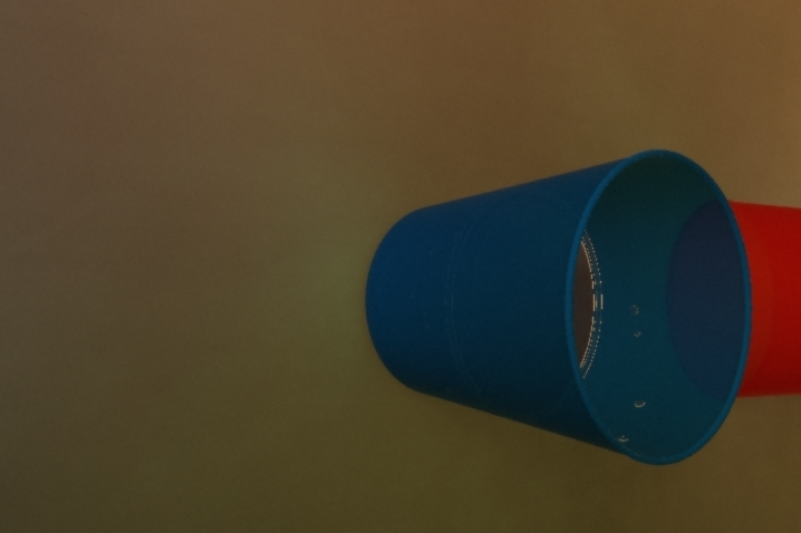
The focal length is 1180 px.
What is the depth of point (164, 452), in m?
0.290
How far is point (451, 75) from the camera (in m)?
0.361
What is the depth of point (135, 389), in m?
0.286
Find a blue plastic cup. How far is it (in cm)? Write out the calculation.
Position in the image: (617, 291)
Edge pixels: (395, 224), (750, 336)
Size in pixels = √((750 − 395)² + (336 − 224)²) = 372 px
True size ≈ 9.9 cm
Depth = focal length × true size ÷ size in pixels = 1180 × 9.9 ÷ 372 = 31.4 cm
